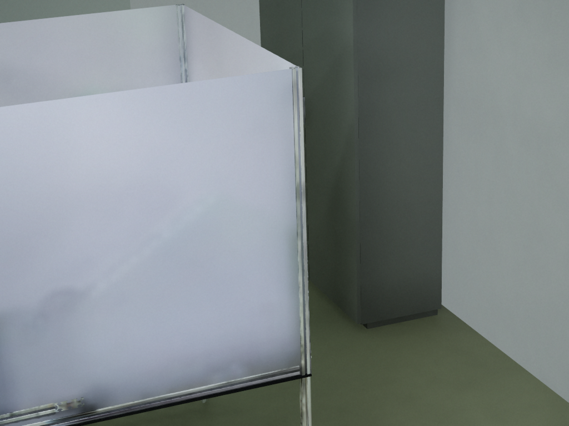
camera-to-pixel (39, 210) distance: 3.52 meters
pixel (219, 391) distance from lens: 3.92 meters
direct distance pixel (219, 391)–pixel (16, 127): 1.09 meters
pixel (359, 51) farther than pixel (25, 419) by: 1.76 meters
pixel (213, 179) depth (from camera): 3.70 meters
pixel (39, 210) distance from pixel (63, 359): 0.48 meters
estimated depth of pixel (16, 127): 3.43 meters
